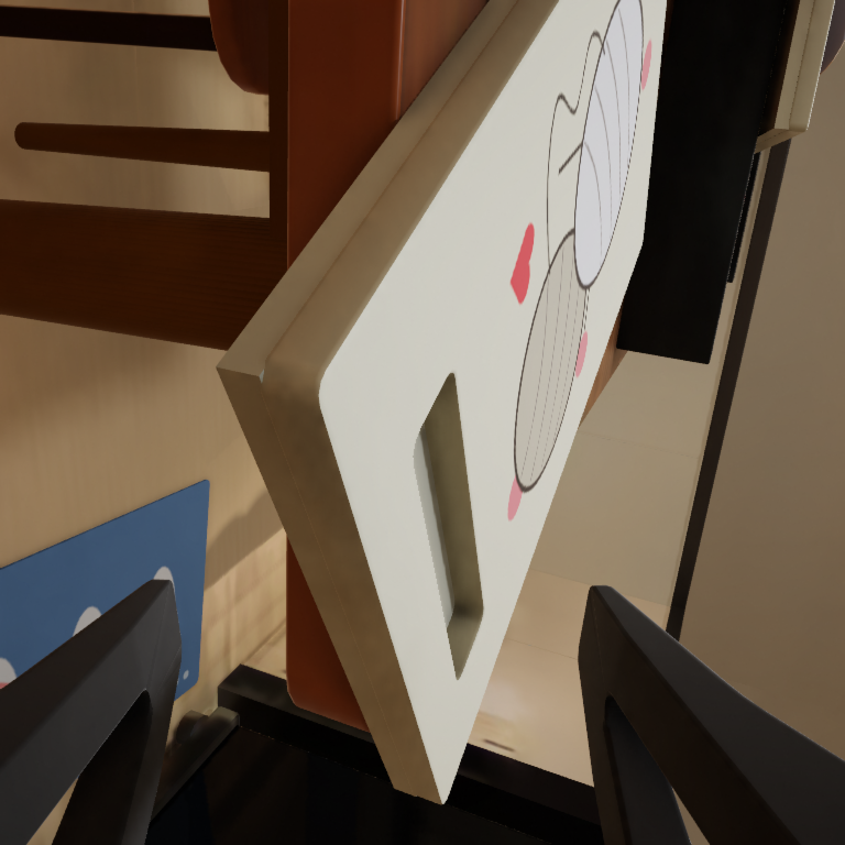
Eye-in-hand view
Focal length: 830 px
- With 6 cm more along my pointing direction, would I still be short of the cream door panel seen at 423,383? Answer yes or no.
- No
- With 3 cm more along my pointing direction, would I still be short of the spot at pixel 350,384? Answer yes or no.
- No
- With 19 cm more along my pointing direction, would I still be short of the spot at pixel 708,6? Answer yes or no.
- Yes
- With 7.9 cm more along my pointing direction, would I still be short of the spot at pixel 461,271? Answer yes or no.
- No
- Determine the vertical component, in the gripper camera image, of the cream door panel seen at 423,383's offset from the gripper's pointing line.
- 1.4 cm up
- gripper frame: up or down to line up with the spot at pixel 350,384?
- Up
